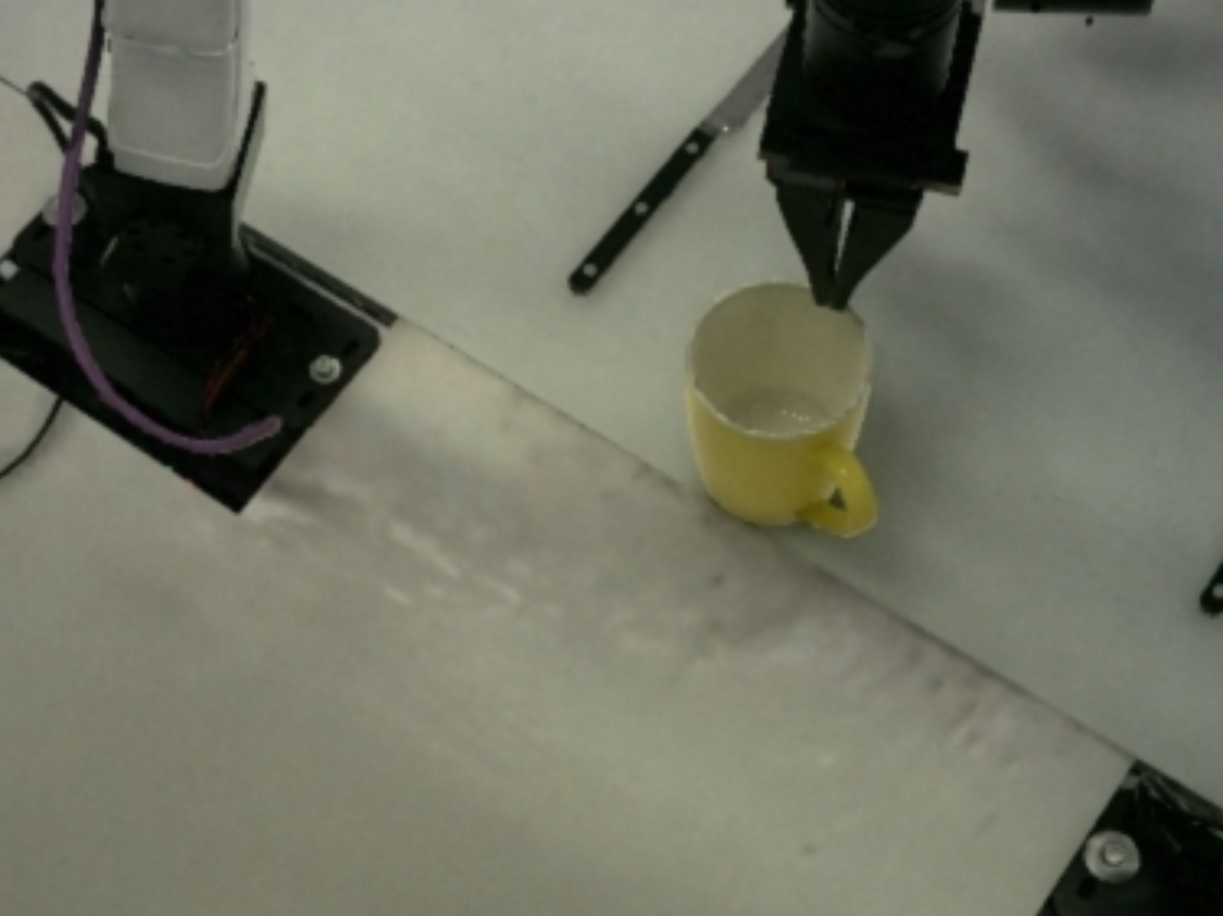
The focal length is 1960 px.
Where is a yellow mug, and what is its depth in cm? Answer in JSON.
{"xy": [751, 369], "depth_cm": 93.2}
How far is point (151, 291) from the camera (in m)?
0.951
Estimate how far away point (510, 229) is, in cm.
101.7
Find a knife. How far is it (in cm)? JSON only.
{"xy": [585, 272], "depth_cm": 99.5}
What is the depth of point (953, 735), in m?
0.875
